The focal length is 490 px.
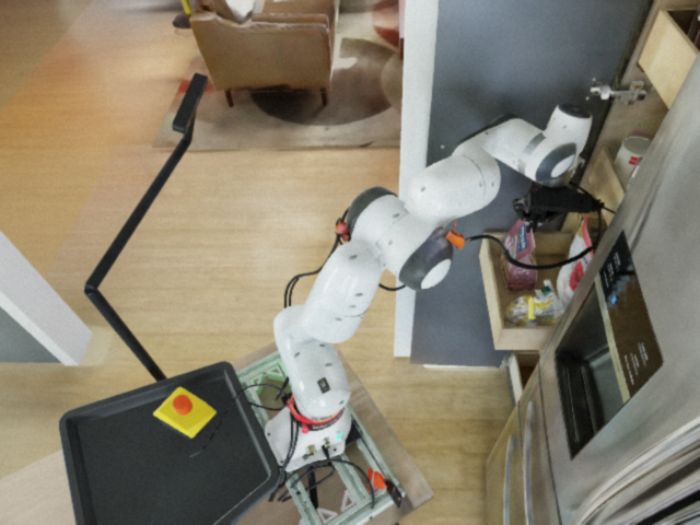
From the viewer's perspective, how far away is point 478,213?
1400 mm

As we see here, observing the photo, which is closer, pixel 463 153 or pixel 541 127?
pixel 463 153

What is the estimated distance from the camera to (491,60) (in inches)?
41.16

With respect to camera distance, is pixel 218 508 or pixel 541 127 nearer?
pixel 218 508

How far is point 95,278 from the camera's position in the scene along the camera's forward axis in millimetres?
998

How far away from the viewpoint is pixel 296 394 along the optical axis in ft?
3.128

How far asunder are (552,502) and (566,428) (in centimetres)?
19.1

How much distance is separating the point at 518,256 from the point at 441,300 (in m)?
0.493

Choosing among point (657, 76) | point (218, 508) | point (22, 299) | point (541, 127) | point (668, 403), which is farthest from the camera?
point (22, 299)

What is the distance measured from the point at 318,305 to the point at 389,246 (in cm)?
16.5

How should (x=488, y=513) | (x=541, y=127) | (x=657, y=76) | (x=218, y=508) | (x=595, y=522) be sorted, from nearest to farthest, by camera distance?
(x=595, y=522) < (x=657, y=76) < (x=218, y=508) < (x=541, y=127) < (x=488, y=513)

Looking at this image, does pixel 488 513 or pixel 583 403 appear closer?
pixel 583 403

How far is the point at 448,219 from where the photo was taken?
84.5 cm

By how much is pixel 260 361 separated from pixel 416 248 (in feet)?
2.480

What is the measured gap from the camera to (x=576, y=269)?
46.77 inches

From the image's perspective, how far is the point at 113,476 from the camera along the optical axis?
43.09 inches

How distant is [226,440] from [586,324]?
835 mm

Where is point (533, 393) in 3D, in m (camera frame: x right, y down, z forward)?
(0.480, 0.342, 1.279)

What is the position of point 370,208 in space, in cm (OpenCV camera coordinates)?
(3.6, -9.6, 86.3)

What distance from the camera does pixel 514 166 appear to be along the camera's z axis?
1.049 metres

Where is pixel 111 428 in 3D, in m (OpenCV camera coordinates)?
(-0.570, 0.395, 1.165)

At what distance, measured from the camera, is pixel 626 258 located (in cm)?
78.0

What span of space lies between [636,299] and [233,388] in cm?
87.4
